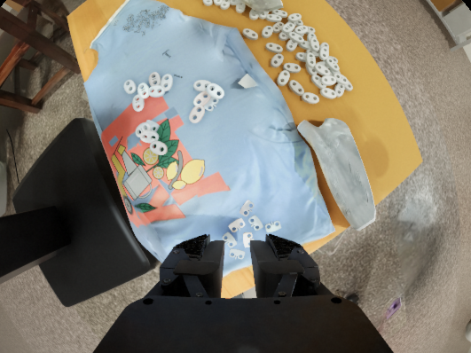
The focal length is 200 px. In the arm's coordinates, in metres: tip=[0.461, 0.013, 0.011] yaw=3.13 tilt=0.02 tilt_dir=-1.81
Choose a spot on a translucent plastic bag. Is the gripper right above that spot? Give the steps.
Translucent plastic bag: pixel (360, 205)
Going straight down, the gripper lands at: (236, 231)
Offset right in the image ≈ 0.137 m
Offset up in the image ≈ 0.036 m
Image right, in the arm's axes = (cos(yaw), sin(yaw)) = (cos(3.13), sin(3.13)) = (-1.000, 0.012)
Image up, in the arm's axes = (-sin(yaw), cos(yaw)) = (-0.012, -1.000)
Move = offset right × image right + offset up × image up = 0.137 × (-1.000, 0.012) + 0.036 × (-0.012, -1.000) = (-0.137, -0.034) m
Target = tip + move = (0.461, 0.013) + (-0.137, -0.034) = (0.324, -0.021) m
Distance to move = √((-0.137)² + (-0.034)²) = 0.141 m
Lined up (within 0.02 m)? 0.141 ≥ 0.02, so no
